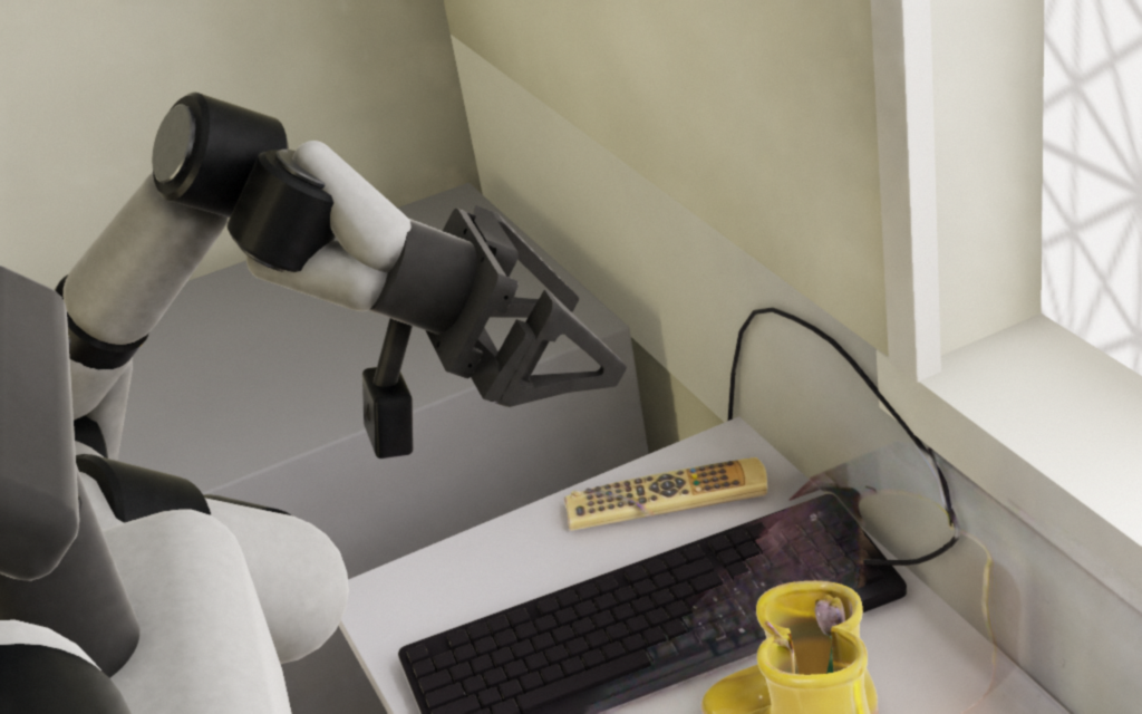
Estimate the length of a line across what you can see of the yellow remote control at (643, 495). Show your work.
Actual size ≈ 19.2 cm
Opposite edges: (566, 510), (765, 474)
Apparent size = sqrt((765 - 566)^2 + (510 - 474)^2) = 202 px
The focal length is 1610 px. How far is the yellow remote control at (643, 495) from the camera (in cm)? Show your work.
Depth = focal length * actual size / apparent size = 1610 * 19.2 / 202 = 153.0 cm
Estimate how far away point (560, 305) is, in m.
0.888
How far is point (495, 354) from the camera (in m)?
0.911
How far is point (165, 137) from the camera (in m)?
0.920
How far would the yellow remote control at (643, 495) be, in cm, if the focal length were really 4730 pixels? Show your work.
Depth = focal length * actual size / apparent size = 4730 * 19.2 / 202 = 449.6 cm
